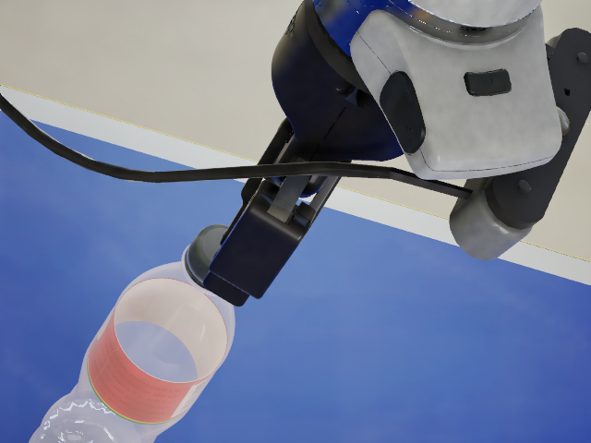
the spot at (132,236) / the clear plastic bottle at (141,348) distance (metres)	0.26
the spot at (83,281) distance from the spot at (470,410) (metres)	0.26
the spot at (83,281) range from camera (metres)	1.34
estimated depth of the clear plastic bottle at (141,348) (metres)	1.12
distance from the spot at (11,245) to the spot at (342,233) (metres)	0.22
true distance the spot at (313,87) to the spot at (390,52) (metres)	0.06
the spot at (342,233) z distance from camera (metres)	1.44
